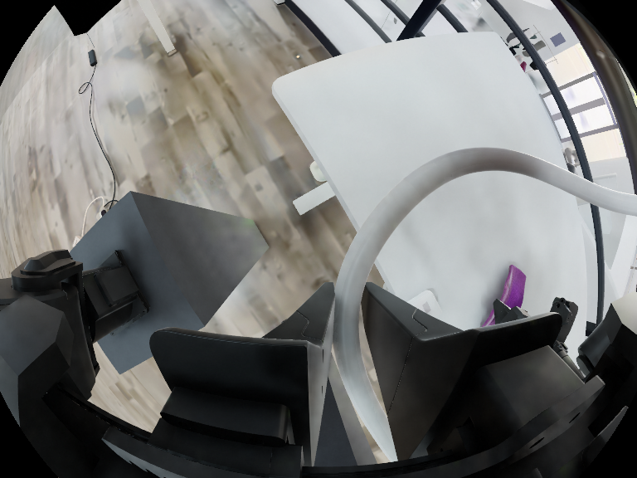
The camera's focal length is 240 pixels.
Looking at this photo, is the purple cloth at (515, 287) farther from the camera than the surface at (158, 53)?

Nope.

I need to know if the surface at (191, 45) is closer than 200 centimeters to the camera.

Yep.

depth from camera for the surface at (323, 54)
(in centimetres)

About 104.3 centimeters.

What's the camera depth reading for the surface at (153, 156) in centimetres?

About 95.1 centimeters.

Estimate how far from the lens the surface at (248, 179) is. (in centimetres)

About 102.4 centimeters.

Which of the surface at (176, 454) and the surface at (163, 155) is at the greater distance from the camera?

The surface at (163, 155).

